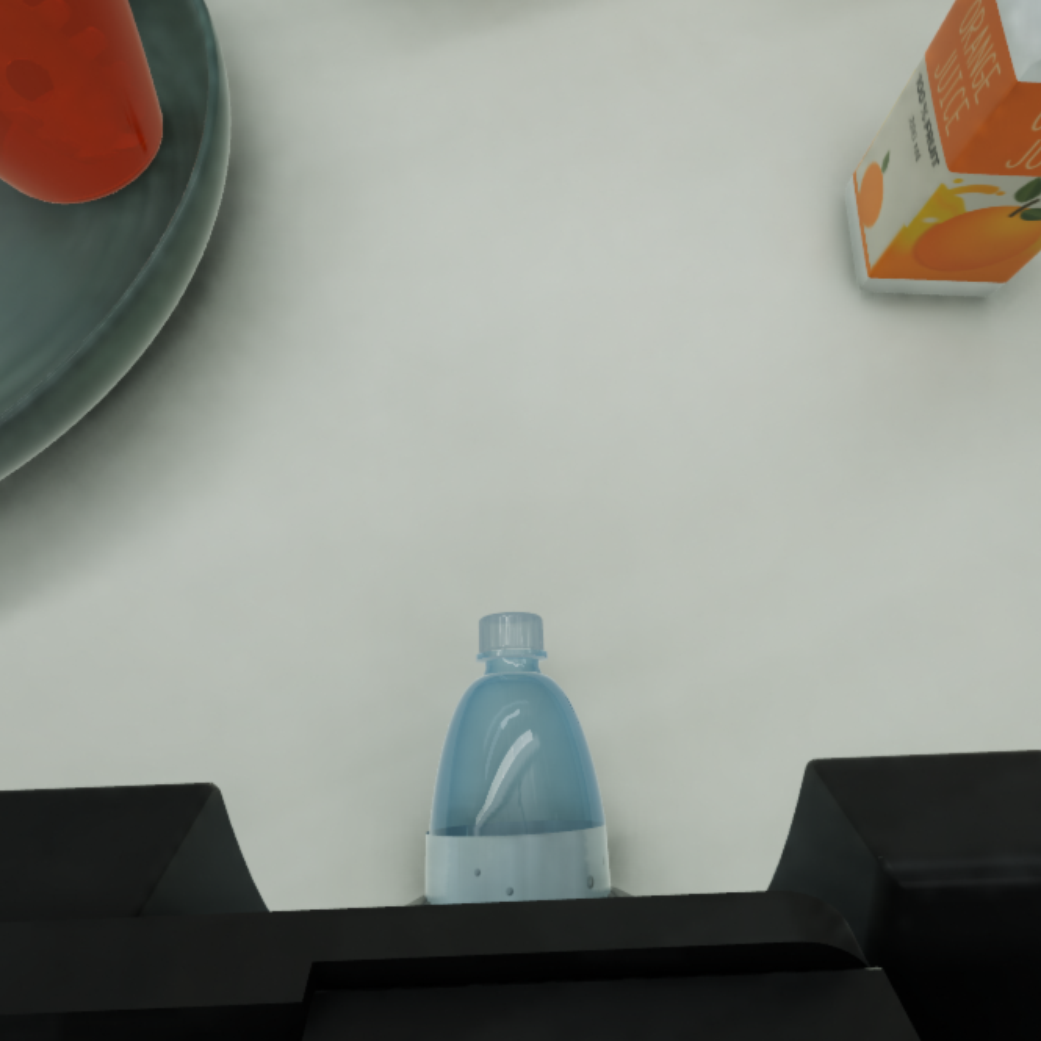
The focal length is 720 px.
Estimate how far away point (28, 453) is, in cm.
17.5
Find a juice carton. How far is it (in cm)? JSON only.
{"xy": [994, 91], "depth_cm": 15.5}
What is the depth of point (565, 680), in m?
0.178
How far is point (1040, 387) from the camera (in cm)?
20.7
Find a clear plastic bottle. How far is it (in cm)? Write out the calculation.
Pixel: (526, 800)
Opposite edges: (440, 759), (591, 753)
Apparent size = sqrt((591 - 440)^2 + (759 - 753)^2) = 151 px
Real size ≈ 3.0 cm
Depth = focal length * real size / apparent size = 720 * 3.0 / 151 = 14.3 cm
